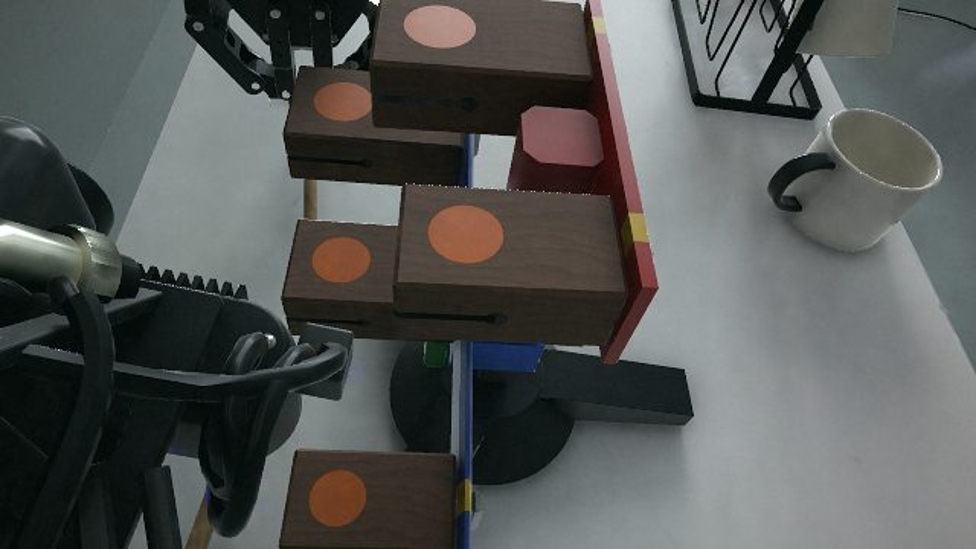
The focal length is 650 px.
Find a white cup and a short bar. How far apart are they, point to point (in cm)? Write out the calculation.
White cup: pixel (828, 195), depth: about 49.1 cm
Short bar: pixel (561, 134), depth: about 23.2 cm
Difference across the image: about 23.1 cm
Depth difference = 49.1 - 23.2 = 25.9 cm
Distance = sqrt(difference across the image^2 + depth difference^2) = sqrt(23.1^2 + 25.9^2) = 34.7 cm
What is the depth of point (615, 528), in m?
0.367
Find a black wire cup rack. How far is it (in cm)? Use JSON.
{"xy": [809, 6], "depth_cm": 52.0}
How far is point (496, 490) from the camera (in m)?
0.370
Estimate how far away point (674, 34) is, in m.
0.669
